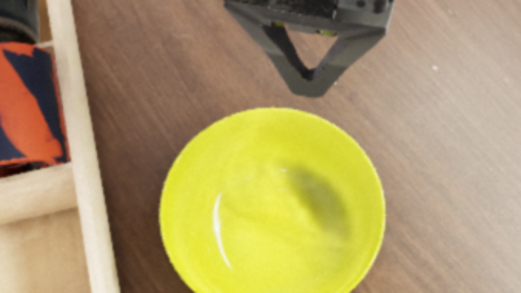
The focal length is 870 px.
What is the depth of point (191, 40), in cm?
53.2
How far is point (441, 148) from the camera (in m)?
0.493
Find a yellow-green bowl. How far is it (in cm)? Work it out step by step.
Position in the image: (261, 207)
Edge pixels: (159, 214), (384, 214)
Size in pixels = 384 − 159 = 225 px
Actual size ≈ 11.1 cm
Depth = focal length × actual size / size in pixels = 870 × 11.1 / 225 = 42.9 cm
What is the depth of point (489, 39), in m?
0.525
